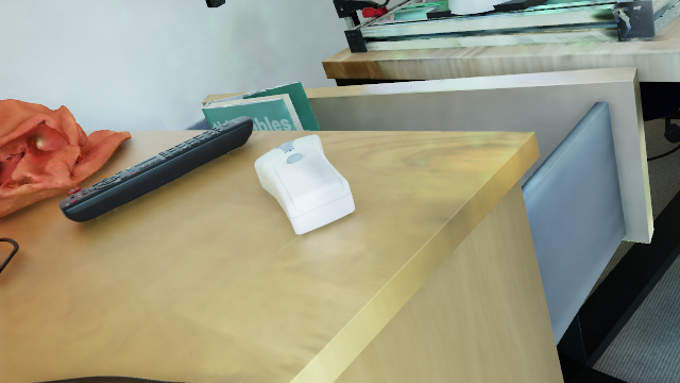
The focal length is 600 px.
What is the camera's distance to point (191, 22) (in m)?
1.209

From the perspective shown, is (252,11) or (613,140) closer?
(613,140)

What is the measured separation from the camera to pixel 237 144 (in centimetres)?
64.5

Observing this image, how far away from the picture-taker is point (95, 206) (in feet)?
1.919

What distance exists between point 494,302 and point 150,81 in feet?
2.972

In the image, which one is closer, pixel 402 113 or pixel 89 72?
pixel 402 113

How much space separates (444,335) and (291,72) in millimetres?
1085

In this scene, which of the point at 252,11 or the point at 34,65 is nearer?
the point at 34,65

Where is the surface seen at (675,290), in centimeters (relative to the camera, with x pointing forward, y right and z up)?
(131.7, 73.6, -21.8)

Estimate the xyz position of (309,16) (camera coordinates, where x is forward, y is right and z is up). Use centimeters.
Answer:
(143.0, -7.2, 41.7)

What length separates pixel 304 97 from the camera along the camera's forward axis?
83.6 centimetres

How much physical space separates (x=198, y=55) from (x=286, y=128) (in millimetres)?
503

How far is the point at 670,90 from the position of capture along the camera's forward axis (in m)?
0.617

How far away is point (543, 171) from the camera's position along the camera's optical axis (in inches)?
21.60

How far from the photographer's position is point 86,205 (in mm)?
579

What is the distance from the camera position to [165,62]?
1175 millimetres

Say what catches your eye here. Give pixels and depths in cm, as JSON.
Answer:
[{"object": "white small remote control", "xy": [302, 162], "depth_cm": 45.9}]

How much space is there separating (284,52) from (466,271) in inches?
41.76
